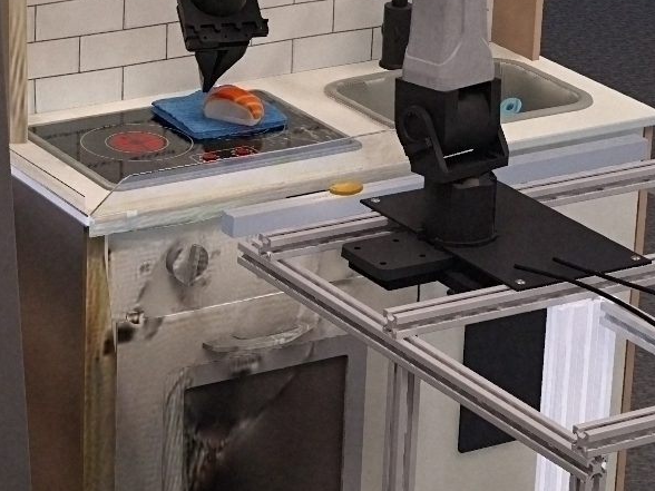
[request] How far off is the surface at (59,266) from whoever took this picture, in metres? Answer in JSON.
[reply] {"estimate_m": 2.92}
[request] What's the length of the vector from the blue folded towel at pixel (188,117) to the salmon sushi at pixel (235,102), in metres? Answer in JSON.
[reply] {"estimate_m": 0.05}
[request] What distance is the gray stove knob at pixel (184,269) from the camera at, in metres? Answer in JSON.
[reply] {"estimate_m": 2.83}
[request] Estimate the real-world distance between the surface at (579,192) and the gray stove knob at pixel (184,269). Measure in metres. Answer in JSON.
[reply] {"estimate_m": 0.37}
[request] the depth at the blue folded towel at pixel (188,117), in metres? Answer in JSON.
[reply] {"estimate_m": 2.99}
[request] Depth estimate for the salmon sushi at pixel (235,102), please. Measure in metres. Answer in JSON.
[reply] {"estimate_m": 2.98}
[request] What distance separates the surface at (67,360) from the camera, in metres? Answer in JSON.
[reply] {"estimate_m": 2.94}
[request] Tell me the distance between the camera and the surface at (423,251). Measure in metres. Answer in JSON.
[reply] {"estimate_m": 2.63}
